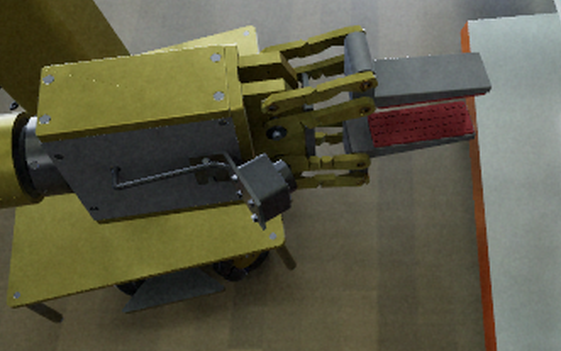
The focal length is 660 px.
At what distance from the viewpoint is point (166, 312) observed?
1.410 meters

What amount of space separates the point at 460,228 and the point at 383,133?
1.033m

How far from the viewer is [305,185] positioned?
0.377m

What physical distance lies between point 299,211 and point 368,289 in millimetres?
235

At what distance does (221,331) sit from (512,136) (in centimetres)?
69.5

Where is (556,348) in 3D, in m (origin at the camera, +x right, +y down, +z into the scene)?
(0.446, 0.278, 1.060)

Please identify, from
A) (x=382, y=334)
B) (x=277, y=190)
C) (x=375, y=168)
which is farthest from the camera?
(x=375, y=168)

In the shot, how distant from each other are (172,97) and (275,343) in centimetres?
108.0

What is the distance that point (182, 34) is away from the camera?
178.6 cm

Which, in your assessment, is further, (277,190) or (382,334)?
(382,334)

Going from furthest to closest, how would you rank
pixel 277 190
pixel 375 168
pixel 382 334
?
pixel 375 168 → pixel 382 334 → pixel 277 190

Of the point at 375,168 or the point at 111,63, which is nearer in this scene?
the point at 111,63

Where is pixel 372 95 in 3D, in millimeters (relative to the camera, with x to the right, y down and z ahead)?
(44, -38, 316)

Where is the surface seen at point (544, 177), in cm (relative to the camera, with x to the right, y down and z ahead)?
(48.8, 0.3, 120.1)

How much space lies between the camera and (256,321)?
1.352 meters

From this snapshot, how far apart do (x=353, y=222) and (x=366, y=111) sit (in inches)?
43.12

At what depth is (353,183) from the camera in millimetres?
381

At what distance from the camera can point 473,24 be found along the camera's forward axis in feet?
4.605

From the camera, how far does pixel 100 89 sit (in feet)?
1.020

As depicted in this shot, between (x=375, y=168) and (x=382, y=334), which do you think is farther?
(x=375, y=168)

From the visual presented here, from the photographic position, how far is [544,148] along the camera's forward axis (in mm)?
1228

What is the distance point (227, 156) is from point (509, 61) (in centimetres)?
115.0

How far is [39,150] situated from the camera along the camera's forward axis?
32.9 centimetres
